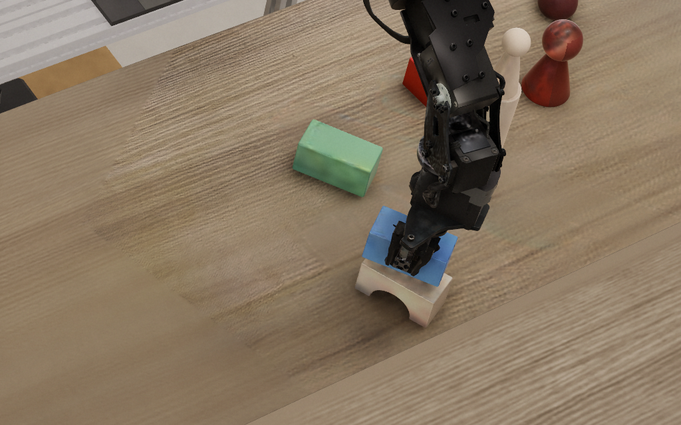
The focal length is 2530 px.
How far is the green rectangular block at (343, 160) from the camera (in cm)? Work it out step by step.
True span ≈ 6.3 cm
Edge pixels: (298, 142), (375, 173)
Apparent span = √((375 − 298)² + (173 − 142)²) = 83 px
Distance = focal length × true span / apparent span = 2530 × 6.3 / 83 = 192.0 cm
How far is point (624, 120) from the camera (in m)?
1.977
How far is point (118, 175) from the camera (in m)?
1.853
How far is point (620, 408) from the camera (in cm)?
162.7
